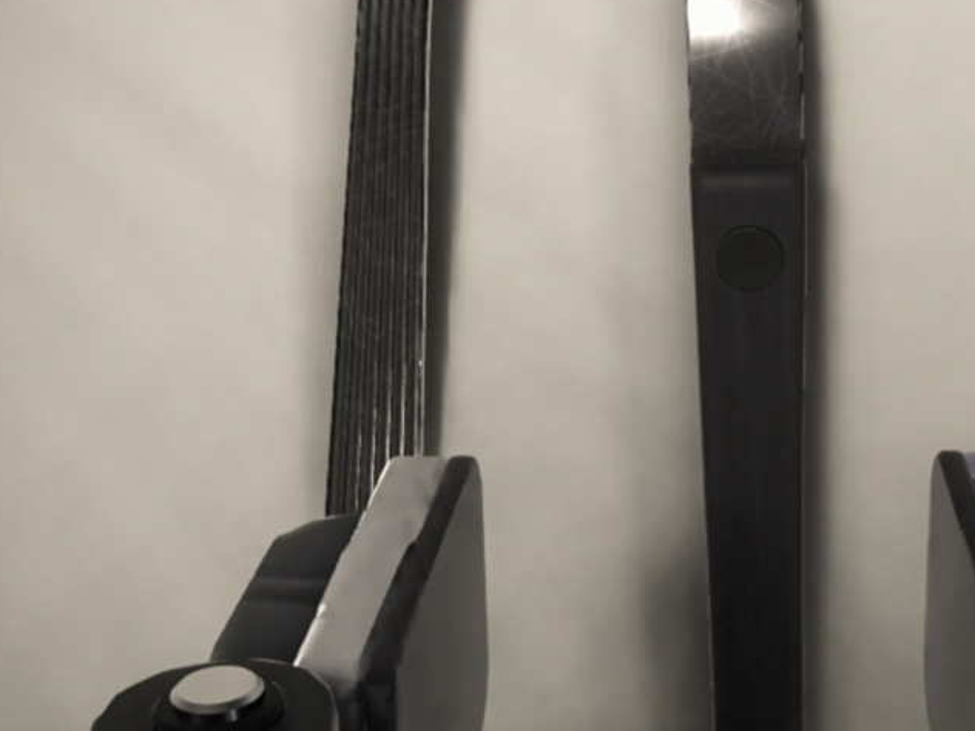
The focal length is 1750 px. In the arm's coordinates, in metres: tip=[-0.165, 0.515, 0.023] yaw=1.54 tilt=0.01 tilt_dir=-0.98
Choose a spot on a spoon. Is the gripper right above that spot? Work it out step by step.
Spoon: at (735, 23)
Going straight down, the gripper lands at: (711, 370)
Error right in the image ≈ 0.002 m
Error up in the image ≈ 0.036 m
Image right, in the arm's axes = (cos(yaw), sin(yaw)) = (cos(1.54), sin(1.54)) = (0.031, 1.000)
Image up, in the arm's axes = (-sin(yaw), cos(yaw)) = (-1.000, 0.031)
Move = error right × image right + error up × image up = 0.002 × (0.031, 1.000) + 0.036 × (-1.000, 0.031) = (-0.036, 0.003) m
Target = tip + move = (-0.165, 0.515) + (-0.036, 0.003) = (-0.201, 0.518) m
Distance to move = √((-0.036)² + 0.003²) = 0.036 m
Lined up (within 0.02 m)? 0.036 ≥ 0.02, so no
